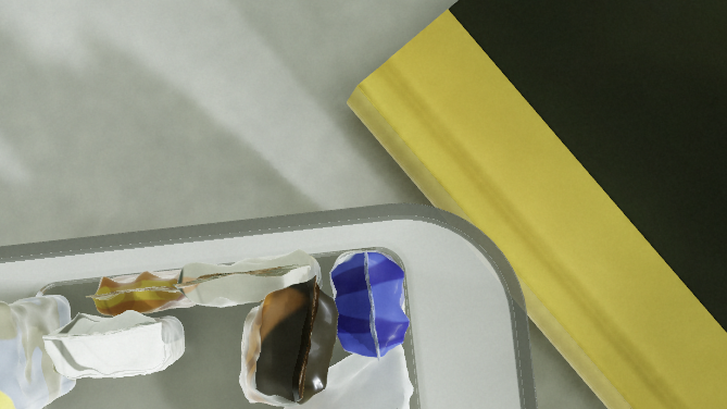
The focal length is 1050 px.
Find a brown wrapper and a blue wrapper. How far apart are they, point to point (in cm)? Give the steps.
Brown wrapper: at (276, 337), depth ≈ 26.9 cm
Blue wrapper: at (374, 334), depth ≈ 28.0 cm
Difference across the image ≈ 2.5 cm
Depth difference = 28.0 − 26.9 = 1.1 cm
Distance = √(difference across the image² + depth difference²) = √(2.5² + 1.1²) = 2.7 cm
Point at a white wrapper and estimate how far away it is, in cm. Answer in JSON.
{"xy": [122, 335], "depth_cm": 27.8}
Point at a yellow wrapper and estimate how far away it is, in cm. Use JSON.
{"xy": [30, 385], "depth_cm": 30.9}
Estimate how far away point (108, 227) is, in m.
0.368
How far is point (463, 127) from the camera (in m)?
0.321
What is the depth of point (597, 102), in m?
0.320
